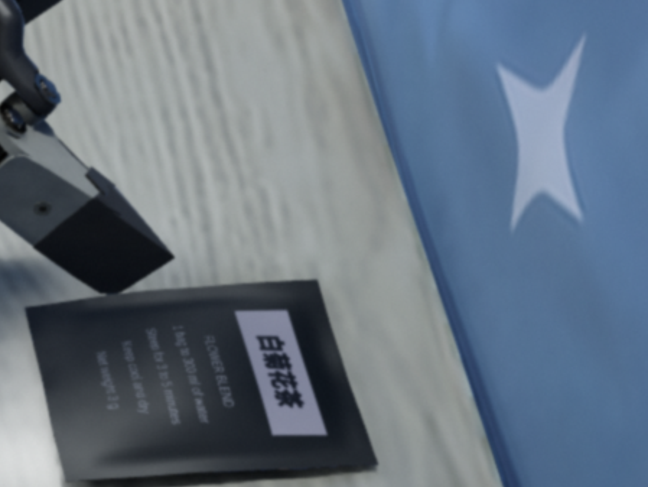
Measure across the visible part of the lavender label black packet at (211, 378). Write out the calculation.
True size ≈ 8.9 cm
Endpoints: (43, 389), (346, 371)
Size in pixels = √((346 - 43)² + (389 - 371)²) = 304 px
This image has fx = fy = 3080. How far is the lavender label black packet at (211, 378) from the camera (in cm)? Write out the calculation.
Depth = focal length × true size / size in pixels = 3080 × 8.9 / 304 = 90.2 cm
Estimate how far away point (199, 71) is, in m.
1.009
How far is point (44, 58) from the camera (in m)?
1.013
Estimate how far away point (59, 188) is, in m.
0.734
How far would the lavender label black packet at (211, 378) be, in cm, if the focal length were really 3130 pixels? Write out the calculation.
Depth = focal length × true size / size in pixels = 3130 × 8.9 / 304 = 91.6 cm
